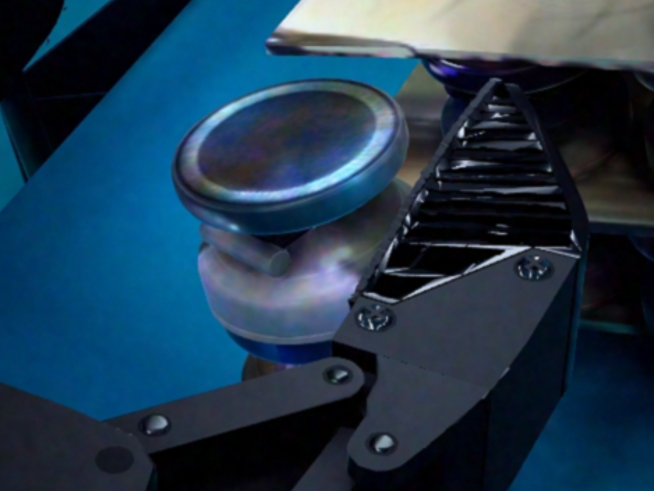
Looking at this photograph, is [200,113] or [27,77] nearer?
[200,113]

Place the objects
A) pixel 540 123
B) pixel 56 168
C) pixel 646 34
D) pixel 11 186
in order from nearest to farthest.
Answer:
pixel 540 123, pixel 646 34, pixel 56 168, pixel 11 186

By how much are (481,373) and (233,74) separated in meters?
0.608

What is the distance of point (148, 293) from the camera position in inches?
31.48

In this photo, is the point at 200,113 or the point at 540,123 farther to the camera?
the point at 200,113

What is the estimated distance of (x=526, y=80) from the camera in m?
0.689

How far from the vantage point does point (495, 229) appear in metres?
0.335

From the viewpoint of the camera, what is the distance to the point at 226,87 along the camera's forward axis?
0.905 meters

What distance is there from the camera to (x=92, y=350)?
0.779m

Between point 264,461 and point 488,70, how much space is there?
1.288ft

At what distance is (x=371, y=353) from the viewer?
315 millimetres

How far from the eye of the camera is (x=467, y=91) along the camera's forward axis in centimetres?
69.8

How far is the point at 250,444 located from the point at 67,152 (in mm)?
592

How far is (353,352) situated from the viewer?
0.316 metres

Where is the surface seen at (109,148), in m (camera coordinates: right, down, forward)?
(-0.080, -0.036, 0.886)

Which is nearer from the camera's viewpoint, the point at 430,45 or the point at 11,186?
the point at 430,45

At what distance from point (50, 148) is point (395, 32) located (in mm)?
935

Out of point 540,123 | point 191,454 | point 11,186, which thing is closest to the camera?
point 191,454

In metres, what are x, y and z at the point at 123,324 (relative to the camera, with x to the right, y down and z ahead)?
(-0.067, 0.026, 0.788)

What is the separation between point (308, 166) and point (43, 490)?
32.8cm

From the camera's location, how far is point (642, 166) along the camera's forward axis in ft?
2.327

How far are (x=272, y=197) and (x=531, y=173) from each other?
24.6 centimetres

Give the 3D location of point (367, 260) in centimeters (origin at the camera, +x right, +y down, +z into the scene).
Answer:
(1.0, 0.4, 60.5)
